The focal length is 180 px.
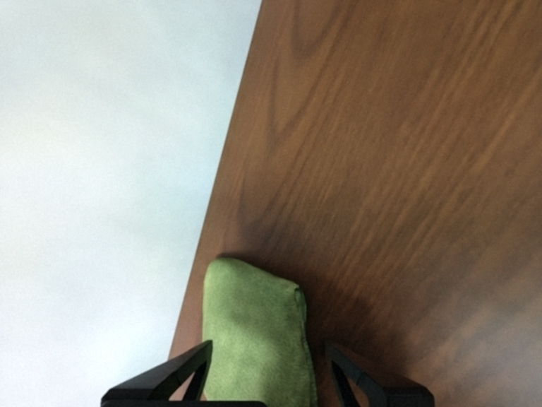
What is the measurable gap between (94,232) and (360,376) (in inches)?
11.08

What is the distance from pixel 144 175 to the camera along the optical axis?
0.713ft

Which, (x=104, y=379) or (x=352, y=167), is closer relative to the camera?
(x=352, y=167)

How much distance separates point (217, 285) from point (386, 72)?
258 mm

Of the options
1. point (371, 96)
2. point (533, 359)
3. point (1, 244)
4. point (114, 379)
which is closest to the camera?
point (533, 359)

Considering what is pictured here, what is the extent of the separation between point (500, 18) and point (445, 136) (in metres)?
0.06

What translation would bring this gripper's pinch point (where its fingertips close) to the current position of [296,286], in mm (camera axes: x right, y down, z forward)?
(23, -51, 6)

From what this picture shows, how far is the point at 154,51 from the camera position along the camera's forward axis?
0.18m

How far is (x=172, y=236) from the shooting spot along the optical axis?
0.27 meters

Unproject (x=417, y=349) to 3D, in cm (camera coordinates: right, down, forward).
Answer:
(9.1, 9.1, 11.0)

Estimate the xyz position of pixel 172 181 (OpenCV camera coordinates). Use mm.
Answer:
(-134, -30, 242)

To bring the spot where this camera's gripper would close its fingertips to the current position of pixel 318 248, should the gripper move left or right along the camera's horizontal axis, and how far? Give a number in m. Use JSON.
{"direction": "right", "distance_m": 0.044}

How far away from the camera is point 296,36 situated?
0.19m

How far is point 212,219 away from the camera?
10.96 inches

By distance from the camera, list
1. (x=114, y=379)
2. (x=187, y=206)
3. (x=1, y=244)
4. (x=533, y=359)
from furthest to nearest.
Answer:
(x=114, y=379)
(x=187, y=206)
(x=1, y=244)
(x=533, y=359)

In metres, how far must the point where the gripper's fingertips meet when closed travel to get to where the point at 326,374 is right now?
0.05

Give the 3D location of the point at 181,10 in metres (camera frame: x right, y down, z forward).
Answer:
(-0.093, -0.201, 0.185)

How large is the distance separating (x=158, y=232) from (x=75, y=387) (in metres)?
0.26

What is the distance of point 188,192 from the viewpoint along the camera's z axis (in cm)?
26.3

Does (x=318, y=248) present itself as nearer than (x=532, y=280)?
No

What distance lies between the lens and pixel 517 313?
0.09 meters

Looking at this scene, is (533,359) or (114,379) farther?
(114,379)

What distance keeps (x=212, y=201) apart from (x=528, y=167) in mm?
293

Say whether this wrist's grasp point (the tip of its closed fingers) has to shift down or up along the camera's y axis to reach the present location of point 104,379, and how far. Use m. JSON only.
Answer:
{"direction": "down", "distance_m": 0.161}

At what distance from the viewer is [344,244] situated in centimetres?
14.4

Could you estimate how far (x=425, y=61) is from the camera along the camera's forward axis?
4.58 inches

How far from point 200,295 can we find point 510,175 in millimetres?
353
